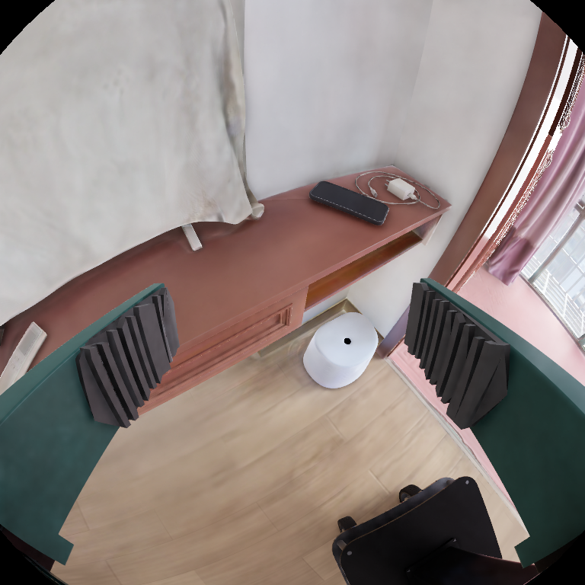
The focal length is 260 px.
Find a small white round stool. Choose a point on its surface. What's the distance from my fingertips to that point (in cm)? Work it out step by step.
Where the fingertips would meet: pixel (291, 316), depth ≈ 8.3 cm
Small white round stool: pixel (338, 367), depth ≈ 89.7 cm
Ahead = object depth - fingertip depth = 89.7 - 8.3 = 81.4 cm
Right of the fingertips ≈ 16.6 cm
Down from the fingertips ≈ 26.2 cm
Distance = sqrt(ahead^2 + right^2 + down^2) = sqrt(81.4^2 + 16.6^2 + 26.2^2) = 87.1 cm
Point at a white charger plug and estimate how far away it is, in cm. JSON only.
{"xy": [403, 190], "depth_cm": 54.8}
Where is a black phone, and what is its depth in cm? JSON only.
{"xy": [332, 197], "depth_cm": 51.7}
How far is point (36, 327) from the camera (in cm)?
28.1
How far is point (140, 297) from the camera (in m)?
0.07
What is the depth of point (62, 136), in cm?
19.7
